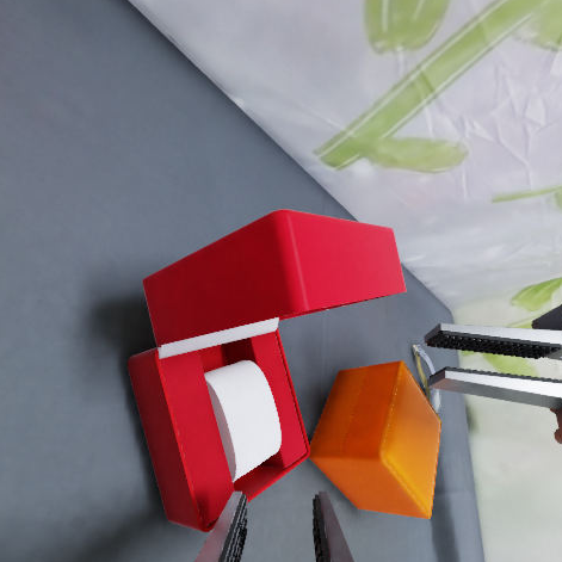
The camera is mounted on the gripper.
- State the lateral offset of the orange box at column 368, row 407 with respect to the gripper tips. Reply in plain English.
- Compared with the fingertips, the orange box at column 368, row 407 sits off to the side by 7.2 centimetres right.
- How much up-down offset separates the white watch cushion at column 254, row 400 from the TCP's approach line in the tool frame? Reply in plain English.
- The up/down move of the end effector in its own frame that lines it up with the white watch cushion is 5.0 centimetres up.
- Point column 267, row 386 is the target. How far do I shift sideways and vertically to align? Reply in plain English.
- The horizontal and vertical correction to target point column 267, row 386 is 1.0 centimetres left and 5.8 centimetres up.
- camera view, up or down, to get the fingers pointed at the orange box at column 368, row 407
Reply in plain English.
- In the wrist camera frame, the gripper points at the orange box at column 368, row 407 by going up.
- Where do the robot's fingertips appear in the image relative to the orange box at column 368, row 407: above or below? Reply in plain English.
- In the image, the robot's fingertips are below the orange box at column 368, row 407.
